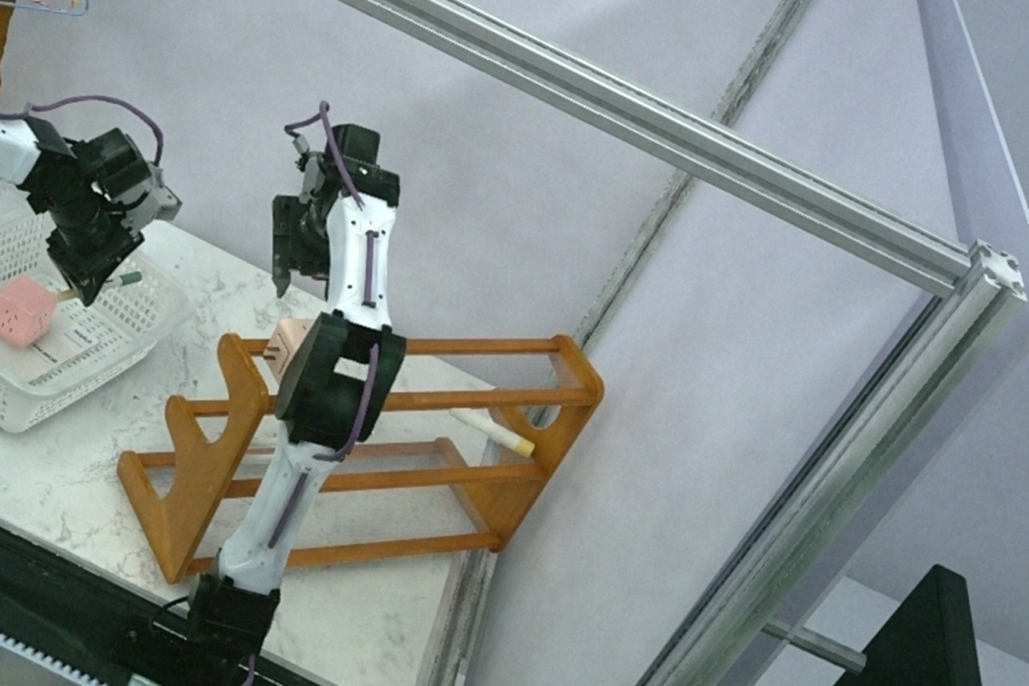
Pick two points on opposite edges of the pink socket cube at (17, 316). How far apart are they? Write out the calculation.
Physical size ≈ 8.3 cm
Edge pixels: (3, 338), (39, 284)
Apparent size = √((39 - 3)² + (338 - 284)²) = 65 px
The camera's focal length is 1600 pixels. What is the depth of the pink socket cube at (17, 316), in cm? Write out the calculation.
Distance = focal length · physical size / apparent size = 1600 · 8.3 / 65 = 204.3 cm
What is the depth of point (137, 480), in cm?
190.5
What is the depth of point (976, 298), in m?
1.030
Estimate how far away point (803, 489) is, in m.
1.164
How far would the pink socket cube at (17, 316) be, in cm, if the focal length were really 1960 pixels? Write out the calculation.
Distance = focal length · physical size / apparent size = 1960 · 8.3 / 65 = 250.3 cm
